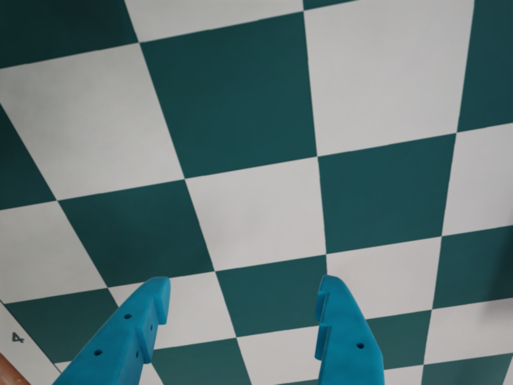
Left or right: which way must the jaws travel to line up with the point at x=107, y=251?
left
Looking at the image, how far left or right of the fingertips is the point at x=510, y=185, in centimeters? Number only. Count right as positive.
12.2
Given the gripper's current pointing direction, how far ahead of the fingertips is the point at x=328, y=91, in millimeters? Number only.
70
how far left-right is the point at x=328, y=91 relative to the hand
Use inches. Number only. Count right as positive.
1.4
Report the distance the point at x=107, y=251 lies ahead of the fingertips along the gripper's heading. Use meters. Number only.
0.065
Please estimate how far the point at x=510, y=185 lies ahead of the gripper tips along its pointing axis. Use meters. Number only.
0.073
